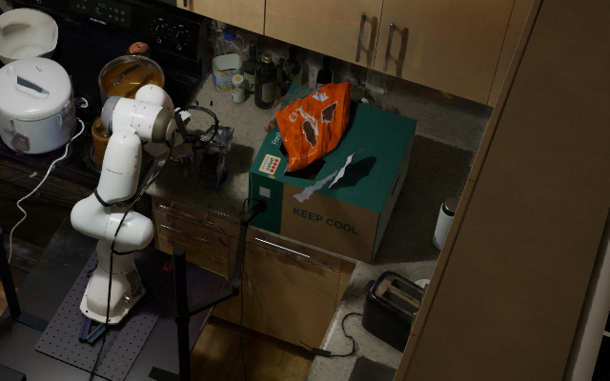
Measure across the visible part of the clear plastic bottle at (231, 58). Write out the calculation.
Actual size ≈ 10.5 cm
Endpoints: (212, 57), (242, 59)
Size in the image = √((242 - 212)² + (59 - 57)²) = 30 px
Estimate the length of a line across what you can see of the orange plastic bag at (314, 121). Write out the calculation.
Actual size ≈ 24.8 cm
Endpoints: (280, 132), (349, 111)
Size in the image = √((349 - 280)² + (132 - 111)²) = 72 px
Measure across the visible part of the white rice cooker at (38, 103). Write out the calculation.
Actual size ≈ 32.8 cm
Endpoints: (38, 57), (38, 154)
Size in the image = 154 - 57 = 97 px
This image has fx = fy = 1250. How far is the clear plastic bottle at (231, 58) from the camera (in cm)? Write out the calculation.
Distance = focal length × actual size / size in the image = 1250 × 10.5 / 30 = 437.5 cm
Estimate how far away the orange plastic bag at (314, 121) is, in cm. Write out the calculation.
Distance = focal length × actual size / size in the image = 1250 × 24.8 / 72 = 430.6 cm
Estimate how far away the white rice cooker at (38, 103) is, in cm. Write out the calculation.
Distance = focal length × actual size / size in the image = 1250 × 32.8 / 97 = 422.7 cm
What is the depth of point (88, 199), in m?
3.703
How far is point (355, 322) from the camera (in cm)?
401.4
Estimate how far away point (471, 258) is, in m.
2.546
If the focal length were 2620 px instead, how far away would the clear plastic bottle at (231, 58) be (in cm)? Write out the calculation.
Distance = focal length × actual size / size in the image = 2620 × 10.5 / 30 = 917.0 cm
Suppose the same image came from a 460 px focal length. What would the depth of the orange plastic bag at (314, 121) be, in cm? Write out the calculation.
Distance = focal length × actual size / size in the image = 460 × 24.8 / 72 = 158.4 cm
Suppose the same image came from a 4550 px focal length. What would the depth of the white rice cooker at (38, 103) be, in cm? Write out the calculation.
Distance = focal length × actual size / size in the image = 4550 × 32.8 / 97 = 1538.6 cm
